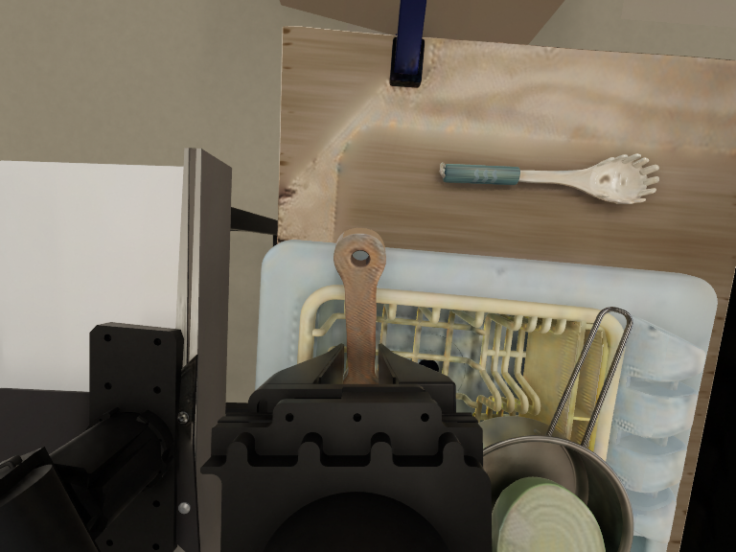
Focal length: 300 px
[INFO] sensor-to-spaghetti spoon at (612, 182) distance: 9.6in
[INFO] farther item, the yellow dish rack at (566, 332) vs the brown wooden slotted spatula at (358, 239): the yellow dish rack
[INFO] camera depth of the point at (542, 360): 7.7in
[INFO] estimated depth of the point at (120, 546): 10.0in
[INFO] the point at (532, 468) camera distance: 7.0in
